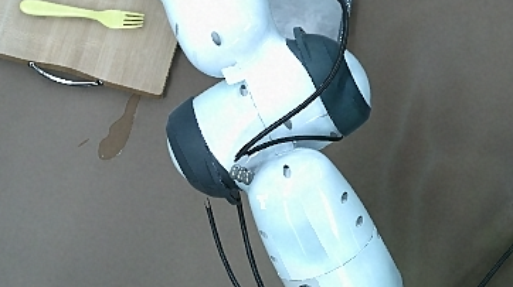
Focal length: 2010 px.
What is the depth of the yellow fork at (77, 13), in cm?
263.1
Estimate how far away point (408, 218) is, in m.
2.55
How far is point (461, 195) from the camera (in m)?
2.56
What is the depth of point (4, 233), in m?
2.53
